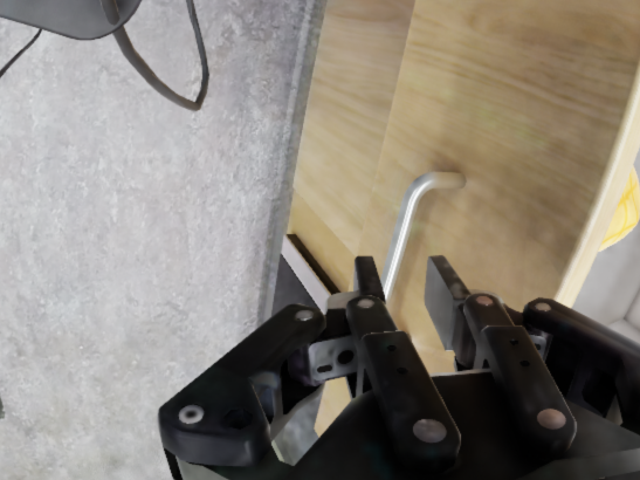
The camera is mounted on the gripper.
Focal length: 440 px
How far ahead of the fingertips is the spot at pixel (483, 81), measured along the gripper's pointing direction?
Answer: Around 1.9 in
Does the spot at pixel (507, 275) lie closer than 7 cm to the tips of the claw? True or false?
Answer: True
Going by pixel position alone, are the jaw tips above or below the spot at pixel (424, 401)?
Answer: Above
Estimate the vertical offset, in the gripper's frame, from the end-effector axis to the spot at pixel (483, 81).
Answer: 3.1 in up
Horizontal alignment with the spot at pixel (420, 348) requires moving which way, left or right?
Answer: Right
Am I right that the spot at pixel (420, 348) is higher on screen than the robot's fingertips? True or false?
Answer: False
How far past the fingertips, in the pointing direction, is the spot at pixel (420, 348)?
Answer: Around 2.0 in
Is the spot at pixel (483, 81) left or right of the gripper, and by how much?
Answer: 1.9 in right
